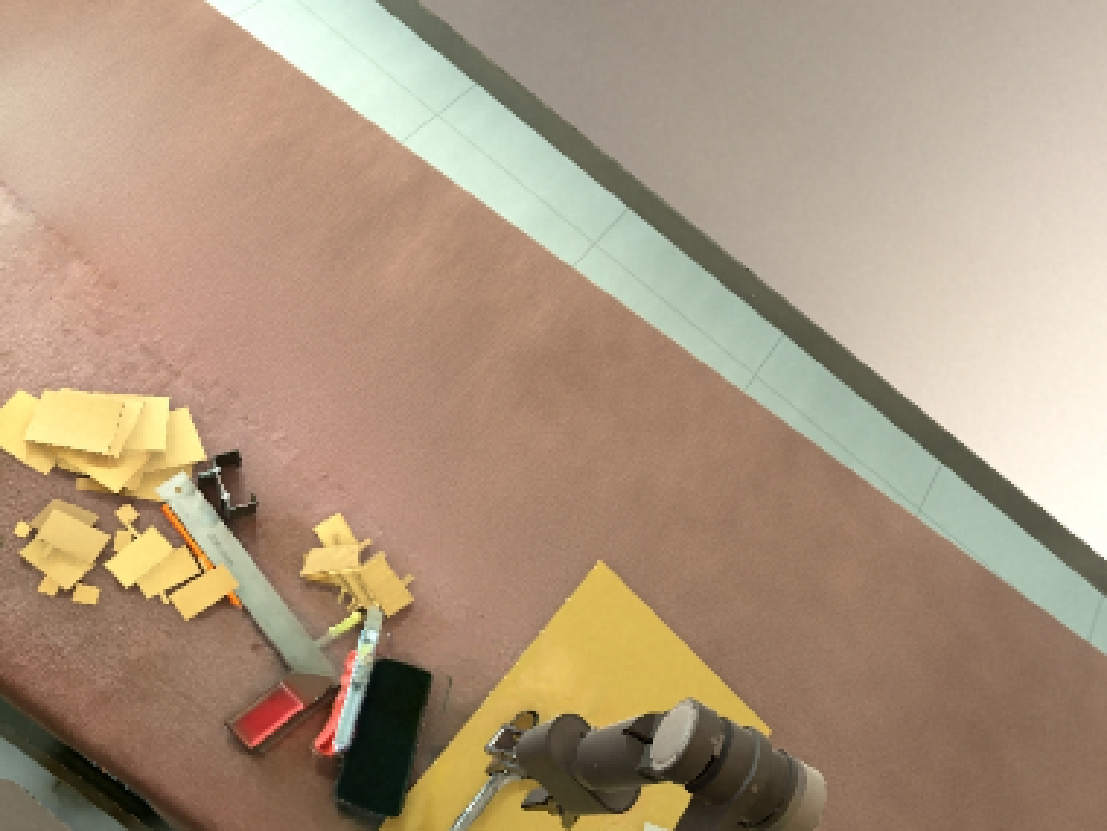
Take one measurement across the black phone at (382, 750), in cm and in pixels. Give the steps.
Actual span ≈ 16.0 cm
Opposite edges: (364, 810), (409, 665)
Span in the image = √((409 − 364)² + (810 − 665)²) = 152 px
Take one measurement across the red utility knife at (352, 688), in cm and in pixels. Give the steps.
Actual span ≈ 16.6 cm
Opposite edges: (326, 756), (381, 616)
Span in the image = √((381 − 326)² + (756 − 616)²) = 150 px
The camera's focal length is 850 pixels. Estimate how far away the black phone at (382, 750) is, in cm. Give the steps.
Distance = focal length × actual span ÷ span in the image = 850 × 16.0 ÷ 152 = 89.5 cm
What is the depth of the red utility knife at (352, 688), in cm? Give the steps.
Distance = focal length × actual span ÷ span in the image = 850 × 16.6 ÷ 150 = 94.1 cm
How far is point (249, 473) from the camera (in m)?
1.007
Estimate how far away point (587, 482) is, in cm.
113.3
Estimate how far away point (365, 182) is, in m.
1.226
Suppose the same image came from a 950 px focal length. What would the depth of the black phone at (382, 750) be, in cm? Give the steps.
Distance = focal length × actual span ÷ span in the image = 950 × 16.0 ÷ 152 = 100.0 cm
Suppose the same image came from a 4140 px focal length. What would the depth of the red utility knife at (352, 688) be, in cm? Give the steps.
Distance = focal length × actual span ÷ span in the image = 4140 × 16.6 ÷ 150 = 458.2 cm
